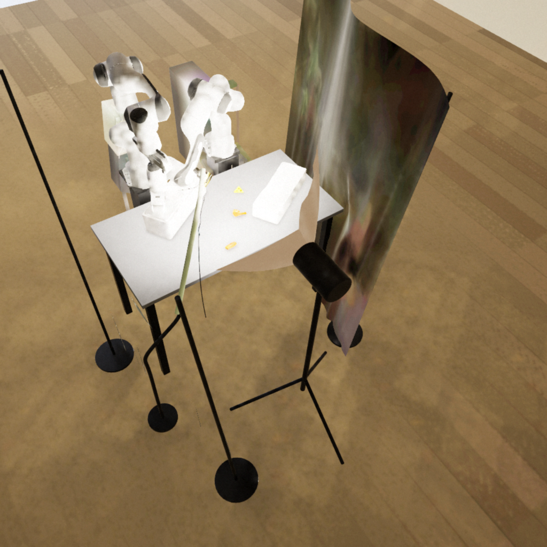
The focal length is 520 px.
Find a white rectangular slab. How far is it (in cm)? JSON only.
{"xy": [271, 205], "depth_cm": 270.6}
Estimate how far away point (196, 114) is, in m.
2.390
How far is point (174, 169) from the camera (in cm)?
242.5
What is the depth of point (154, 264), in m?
2.534
